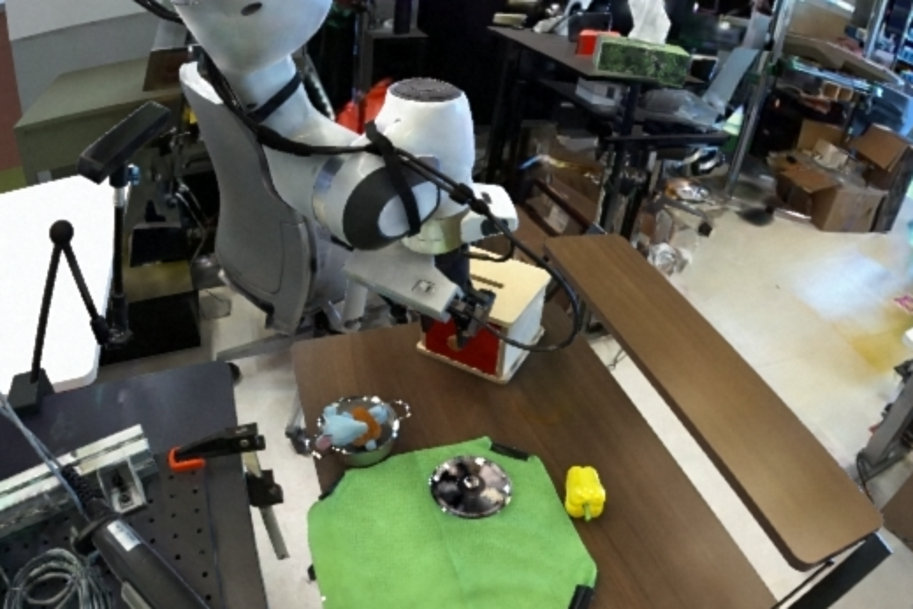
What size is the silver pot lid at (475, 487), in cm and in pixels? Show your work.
Physical size ~ 9.7 cm
Opposite edges: (429, 487), (511, 487)
Apparent size = 511 - 429 = 82 px
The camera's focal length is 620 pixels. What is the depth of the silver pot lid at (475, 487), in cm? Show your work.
Distance from the camera = focal length * physical size / apparent size = 620 * 9.7 / 82 = 73.3 cm
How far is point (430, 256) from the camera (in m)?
0.64
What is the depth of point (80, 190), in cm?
114.9
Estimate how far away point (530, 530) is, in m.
0.69
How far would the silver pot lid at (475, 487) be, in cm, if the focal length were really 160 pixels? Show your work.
Distance from the camera = focal length * physical size / apparent size = 160 * 9.7 / 82 = 18.9 cm
